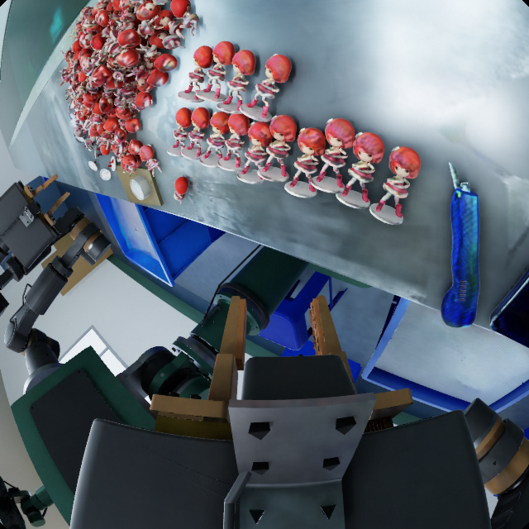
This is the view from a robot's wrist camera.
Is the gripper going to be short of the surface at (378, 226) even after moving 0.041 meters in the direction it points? yes
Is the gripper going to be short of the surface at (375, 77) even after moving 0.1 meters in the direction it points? no
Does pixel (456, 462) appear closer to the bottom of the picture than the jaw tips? yes
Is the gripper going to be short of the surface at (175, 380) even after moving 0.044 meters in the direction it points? yes
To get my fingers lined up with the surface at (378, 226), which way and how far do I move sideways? right 82 millimeters
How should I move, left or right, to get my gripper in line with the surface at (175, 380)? left
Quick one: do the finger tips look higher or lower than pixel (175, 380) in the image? higher
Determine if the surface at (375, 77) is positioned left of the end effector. no
